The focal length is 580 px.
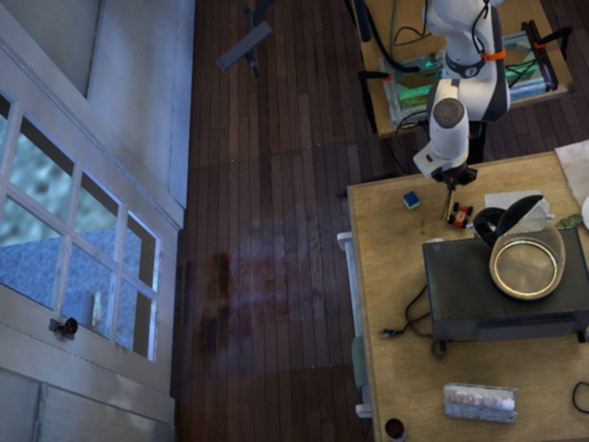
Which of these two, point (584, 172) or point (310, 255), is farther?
point (310, 255)

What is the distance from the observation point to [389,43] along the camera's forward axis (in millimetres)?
2071

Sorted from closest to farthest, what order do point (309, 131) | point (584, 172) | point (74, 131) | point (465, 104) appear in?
point (465, 104), point (584, 172), point (74, 131), point (309, 131)

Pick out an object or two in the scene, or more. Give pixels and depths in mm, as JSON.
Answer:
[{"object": "spice jar", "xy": [395, 424], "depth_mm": 1358}, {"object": "black power cord", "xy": [390, 333], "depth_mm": 1543}, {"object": "kettle", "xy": [511, 268], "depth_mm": 1202}, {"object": "orange toy car", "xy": [462, 217], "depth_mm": 1637}]

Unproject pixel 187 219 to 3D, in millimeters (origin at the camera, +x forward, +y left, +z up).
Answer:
(3006, 552, 6)

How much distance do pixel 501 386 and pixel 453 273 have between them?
12.48 inches

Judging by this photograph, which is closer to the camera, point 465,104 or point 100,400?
point 465,104

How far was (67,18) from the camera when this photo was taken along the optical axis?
7.301 ft

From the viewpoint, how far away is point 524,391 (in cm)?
141.7

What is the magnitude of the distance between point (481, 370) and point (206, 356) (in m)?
1.484

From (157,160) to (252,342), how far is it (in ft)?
3.248

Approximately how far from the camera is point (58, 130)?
206.4cm

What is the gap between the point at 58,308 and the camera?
190.8 centimetres

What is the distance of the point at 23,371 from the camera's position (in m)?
1.659

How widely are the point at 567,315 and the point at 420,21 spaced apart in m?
1.215

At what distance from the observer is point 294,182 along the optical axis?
9.663 feet

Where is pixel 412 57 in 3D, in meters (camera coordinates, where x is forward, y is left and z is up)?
(2.018, -0.408, 0.567)

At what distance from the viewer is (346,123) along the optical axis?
3028 millimetres
